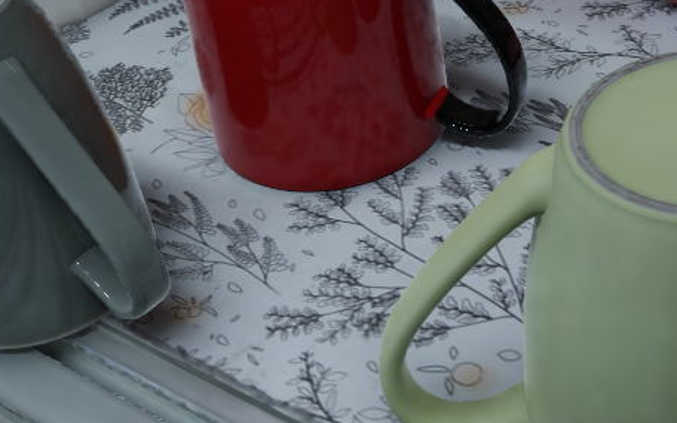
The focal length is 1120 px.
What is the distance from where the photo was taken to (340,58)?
1.192 ft

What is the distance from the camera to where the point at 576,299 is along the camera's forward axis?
0.23m

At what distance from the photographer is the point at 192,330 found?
35.2 centimetres

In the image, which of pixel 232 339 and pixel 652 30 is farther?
pixel 652 30

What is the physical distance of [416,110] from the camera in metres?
0.39

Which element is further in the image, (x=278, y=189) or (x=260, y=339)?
(x=278, y=189)

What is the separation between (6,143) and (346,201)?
0.397ft

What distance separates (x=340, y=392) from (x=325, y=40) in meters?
0.11

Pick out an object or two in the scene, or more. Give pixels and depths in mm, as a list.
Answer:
- red mug [287,80]: 367 mm

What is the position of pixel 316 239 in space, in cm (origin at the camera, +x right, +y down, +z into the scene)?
(-0.7, 1.0, 37.6)

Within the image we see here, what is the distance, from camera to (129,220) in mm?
320

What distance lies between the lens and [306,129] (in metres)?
0.38

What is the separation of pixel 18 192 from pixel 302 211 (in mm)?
102

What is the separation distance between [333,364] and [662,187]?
142mm

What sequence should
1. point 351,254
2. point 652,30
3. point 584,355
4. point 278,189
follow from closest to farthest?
point 584,355 → point 351,254 → point 278,189 → point 652,30

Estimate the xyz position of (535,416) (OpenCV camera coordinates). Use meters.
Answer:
(0.047, 0.049, 0.265)

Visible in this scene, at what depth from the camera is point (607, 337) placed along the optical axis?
0.732 feet

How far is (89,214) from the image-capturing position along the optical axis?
31.5 centimetres
